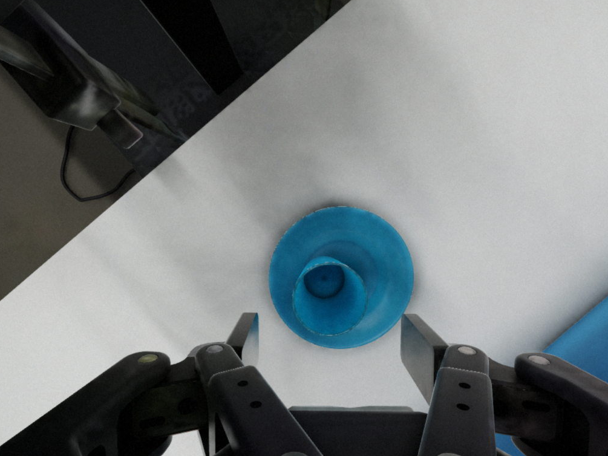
The camera is separated from the blue toy tumbler seen at (325, 295) by 9.2 inches.
Of the two, the point at (103, 80) and the point at (376, 349), the one nearest the camera is the point at (103, 80).
The distance from the camera to the point at (88, 203) is 34.9 inches.
The point at (275, 104) is at a depth of 9.0 inches.
